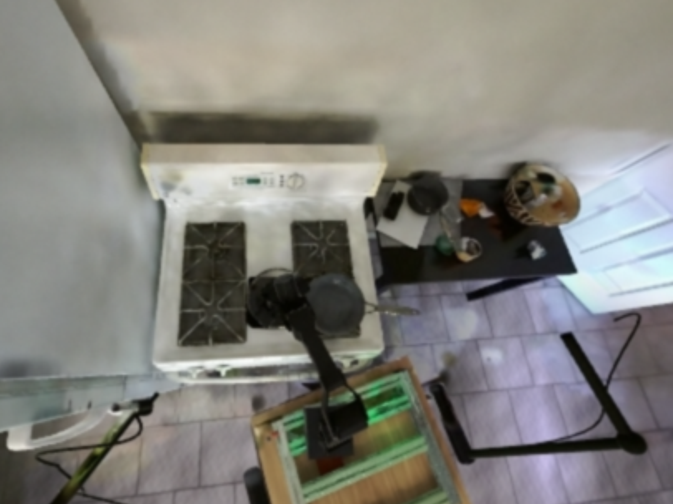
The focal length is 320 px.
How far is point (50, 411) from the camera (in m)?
0.570
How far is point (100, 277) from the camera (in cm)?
75.8
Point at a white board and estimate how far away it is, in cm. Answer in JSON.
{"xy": [403, 222], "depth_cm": 146.0}
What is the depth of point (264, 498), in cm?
99.7
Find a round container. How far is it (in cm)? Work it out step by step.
Position in the image: (541, 176)
Endpoints: (505, 194), (578, 194)
Size in pixels = 578 - 505 = 73 px
True size ~ 32.9 cm
Depth = focal length * true size / size in pixels = 320 * 32.9 / 73 = 144.2 cm
